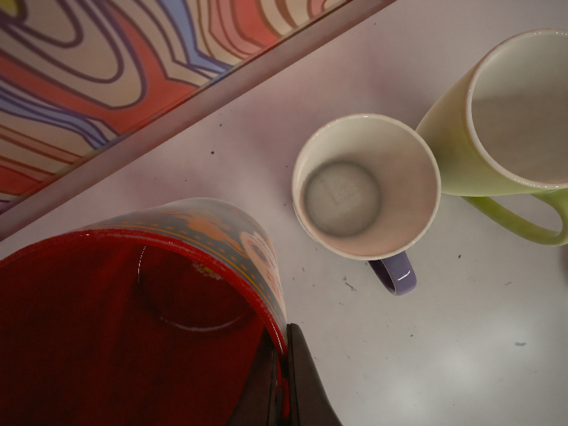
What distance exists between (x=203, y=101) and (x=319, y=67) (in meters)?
0.118

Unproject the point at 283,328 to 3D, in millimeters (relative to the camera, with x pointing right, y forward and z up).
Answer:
(0, 86, -38)

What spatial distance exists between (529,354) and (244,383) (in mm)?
284

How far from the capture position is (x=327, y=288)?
0.782 ft

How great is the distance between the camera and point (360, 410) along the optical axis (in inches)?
9.16

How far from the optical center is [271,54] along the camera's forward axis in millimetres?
264

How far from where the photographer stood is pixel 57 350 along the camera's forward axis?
0.114 metres

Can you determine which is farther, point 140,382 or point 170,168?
point 170,168

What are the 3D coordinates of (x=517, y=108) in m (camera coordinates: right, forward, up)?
(0.165, 0.187, 0.074)

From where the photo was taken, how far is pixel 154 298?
0.182m

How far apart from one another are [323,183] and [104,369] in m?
0.193

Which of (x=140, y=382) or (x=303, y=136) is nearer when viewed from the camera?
(x=140, y=382)

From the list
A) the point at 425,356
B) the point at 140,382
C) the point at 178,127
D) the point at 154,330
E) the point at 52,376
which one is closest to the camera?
the point at 52,376

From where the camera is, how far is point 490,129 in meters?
0.211

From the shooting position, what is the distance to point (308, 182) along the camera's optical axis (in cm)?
23.5

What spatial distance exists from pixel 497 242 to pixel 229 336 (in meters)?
0.238

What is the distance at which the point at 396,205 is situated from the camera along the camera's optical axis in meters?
0.204

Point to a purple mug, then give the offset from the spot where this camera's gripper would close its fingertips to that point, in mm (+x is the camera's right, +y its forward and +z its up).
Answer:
[348,180], offset (59, 137, 75)
